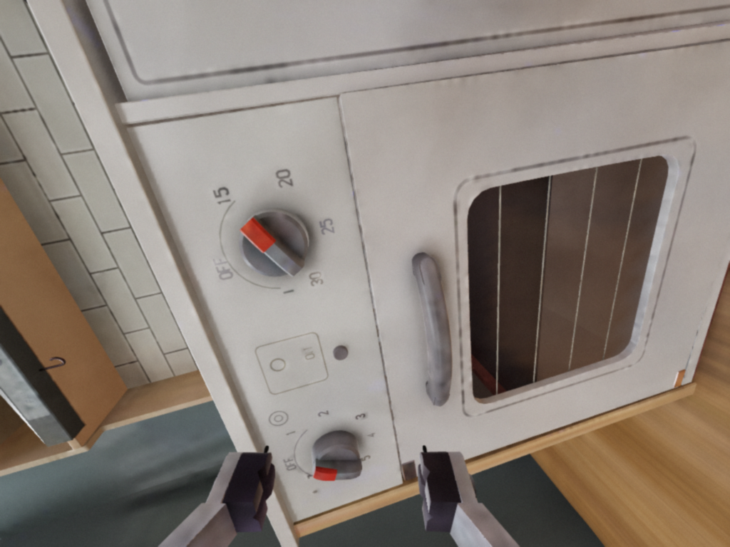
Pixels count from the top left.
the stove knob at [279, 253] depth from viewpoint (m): 0.15
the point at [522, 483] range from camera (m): 0.64
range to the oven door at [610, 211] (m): 0.23
